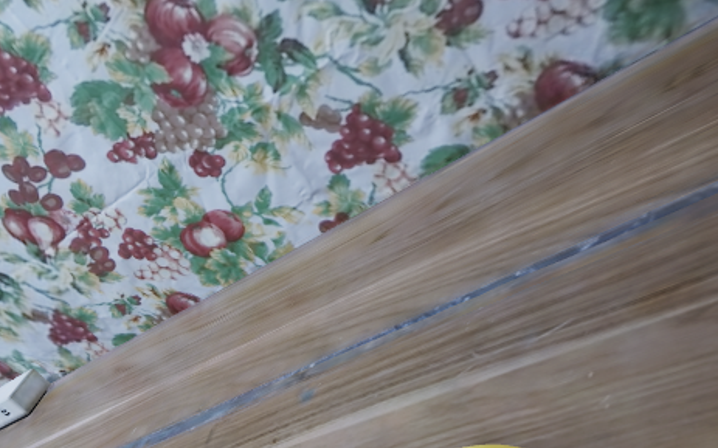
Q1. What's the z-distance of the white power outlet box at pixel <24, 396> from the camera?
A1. 993 millimeters.

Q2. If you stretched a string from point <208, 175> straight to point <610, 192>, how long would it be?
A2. 481 millimeters.

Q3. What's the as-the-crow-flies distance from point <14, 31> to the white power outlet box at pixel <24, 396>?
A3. 623 millimeters.

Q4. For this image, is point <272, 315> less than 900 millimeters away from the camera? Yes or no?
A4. Yes.

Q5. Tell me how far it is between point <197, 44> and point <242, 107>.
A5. 86 millimeters.

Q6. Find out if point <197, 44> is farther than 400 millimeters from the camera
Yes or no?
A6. Yes.

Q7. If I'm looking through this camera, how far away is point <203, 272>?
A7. 866 millimeters.

